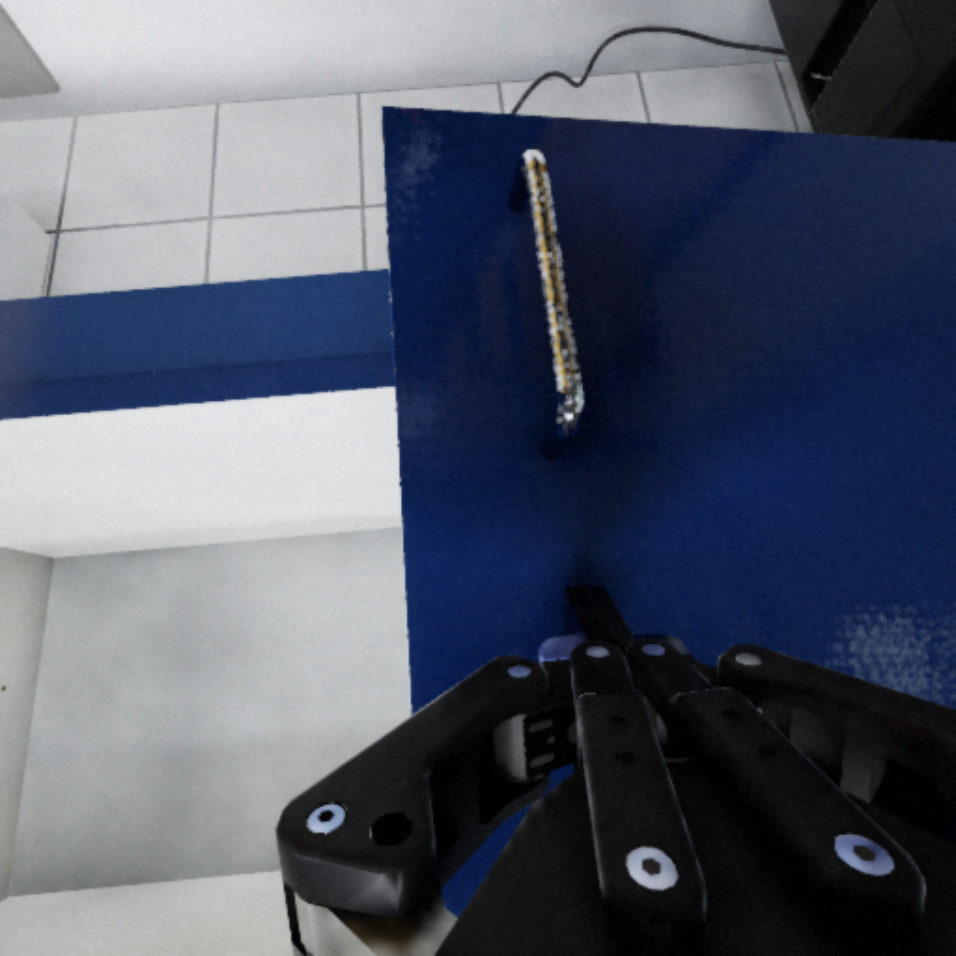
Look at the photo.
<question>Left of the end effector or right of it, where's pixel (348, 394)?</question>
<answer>left</answer>
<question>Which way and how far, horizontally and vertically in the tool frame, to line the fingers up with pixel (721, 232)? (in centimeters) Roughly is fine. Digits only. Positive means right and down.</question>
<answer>[7, -13]</answer>
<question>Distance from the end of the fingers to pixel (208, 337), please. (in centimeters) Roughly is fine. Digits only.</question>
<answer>25</answer>
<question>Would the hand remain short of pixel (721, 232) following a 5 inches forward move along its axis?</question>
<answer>no</answer>
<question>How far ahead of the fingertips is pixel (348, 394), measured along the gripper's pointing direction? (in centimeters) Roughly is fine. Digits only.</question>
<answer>14</answer>
